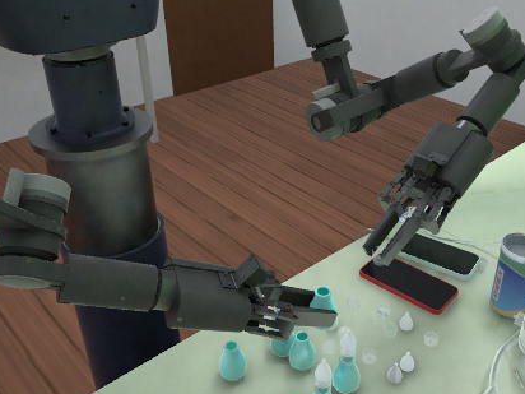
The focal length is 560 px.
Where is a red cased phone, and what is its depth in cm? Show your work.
Location: (435, 302)
Edge pixels: (368, 262), (450, 303)
Apparent size = sqrt((450 - 368)**2 + (303 - 262)**2) = 92 px
True size ~ 15.9 cm
Depth = focal length * true size / apparent size = 560 * 15.9 / 92 = 96.8 cm
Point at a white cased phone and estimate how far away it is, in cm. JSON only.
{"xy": [422, 245], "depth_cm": 102.2}
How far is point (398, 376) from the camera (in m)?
0.76
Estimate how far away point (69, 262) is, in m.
0.54
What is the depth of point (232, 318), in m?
0.59
